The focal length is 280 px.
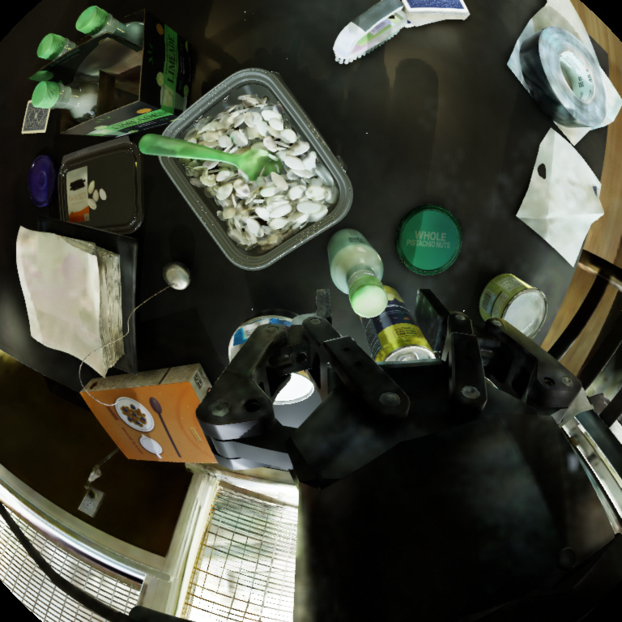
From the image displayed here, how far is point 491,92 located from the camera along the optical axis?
233 millimetres

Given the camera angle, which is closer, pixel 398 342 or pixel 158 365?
pixel 398 342

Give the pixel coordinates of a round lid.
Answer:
[40, 166]

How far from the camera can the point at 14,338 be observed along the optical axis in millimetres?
429

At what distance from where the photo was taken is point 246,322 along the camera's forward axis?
1.003ft

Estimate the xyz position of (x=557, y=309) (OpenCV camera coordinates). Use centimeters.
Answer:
(42.3, -0.2, 35.7)

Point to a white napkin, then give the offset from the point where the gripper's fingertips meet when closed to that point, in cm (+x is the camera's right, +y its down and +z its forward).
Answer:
[567, 177], offset (34.0, -19.1, 9.1)

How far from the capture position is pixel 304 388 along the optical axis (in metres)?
0.32

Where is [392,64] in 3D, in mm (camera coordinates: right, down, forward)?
(95, -288, 233)

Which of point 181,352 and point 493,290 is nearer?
point 493,290

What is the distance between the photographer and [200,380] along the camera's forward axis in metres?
0.40

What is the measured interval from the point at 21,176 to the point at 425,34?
2.207ft

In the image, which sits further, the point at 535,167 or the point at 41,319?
the point at 41,319

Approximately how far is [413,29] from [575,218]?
0.35 m

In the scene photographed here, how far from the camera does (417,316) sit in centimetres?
16.4

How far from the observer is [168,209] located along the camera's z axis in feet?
1.04

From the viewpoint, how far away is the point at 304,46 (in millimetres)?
227

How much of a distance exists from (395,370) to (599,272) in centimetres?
89.4

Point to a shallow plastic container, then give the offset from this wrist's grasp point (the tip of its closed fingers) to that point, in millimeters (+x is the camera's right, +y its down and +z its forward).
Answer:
(123, 215), offset (-294, -124, 142)

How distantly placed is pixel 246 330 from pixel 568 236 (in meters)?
0.48
